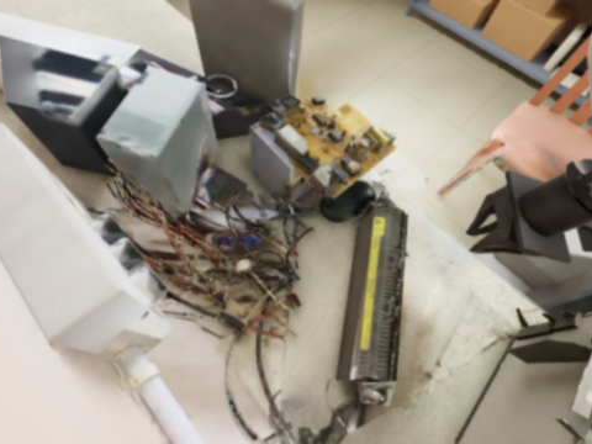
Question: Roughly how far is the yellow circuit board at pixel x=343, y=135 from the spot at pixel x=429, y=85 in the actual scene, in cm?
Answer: 185.7

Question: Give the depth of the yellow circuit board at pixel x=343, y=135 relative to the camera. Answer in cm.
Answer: 50.7

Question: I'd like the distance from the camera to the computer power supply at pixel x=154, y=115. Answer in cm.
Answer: 41.4

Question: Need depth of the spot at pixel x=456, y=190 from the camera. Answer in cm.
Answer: 162.2

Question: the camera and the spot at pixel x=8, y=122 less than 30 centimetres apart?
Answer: Nope.

